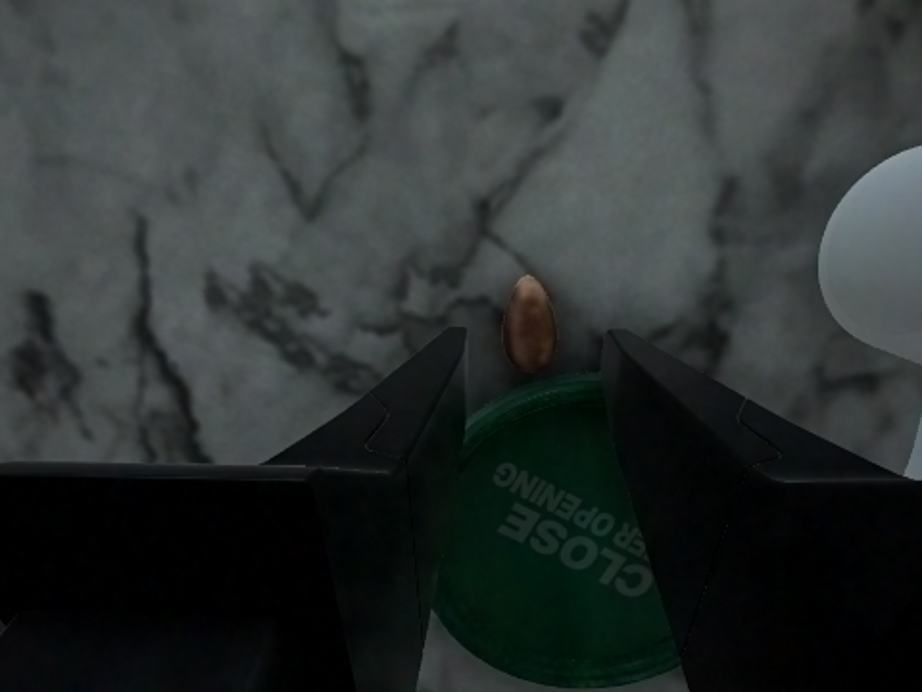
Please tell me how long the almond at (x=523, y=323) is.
2.2 cm

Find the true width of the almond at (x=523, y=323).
1.2 cm

